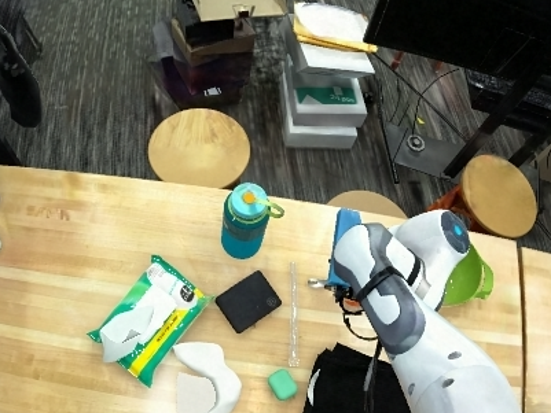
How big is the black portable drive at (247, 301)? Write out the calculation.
True span ≈ 11.9 cm
Opposite edges: (225, 317), (271, 286)
Apparent span = √((271 - 225)² + (317 - 286)²) = 55 px
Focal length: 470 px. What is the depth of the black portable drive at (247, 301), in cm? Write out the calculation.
Distance from the camera = focal length × true span / apparent span = 470 × 11.9 / 55 = 101.7 cm
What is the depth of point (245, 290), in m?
1.003
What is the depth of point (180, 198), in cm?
108.3
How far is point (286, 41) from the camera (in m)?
2.144
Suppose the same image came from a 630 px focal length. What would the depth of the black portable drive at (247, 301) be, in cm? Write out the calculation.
Distance from the camera = focal length × true span / apparent span = 630 × 11.9 / 55 = 136.3 cm
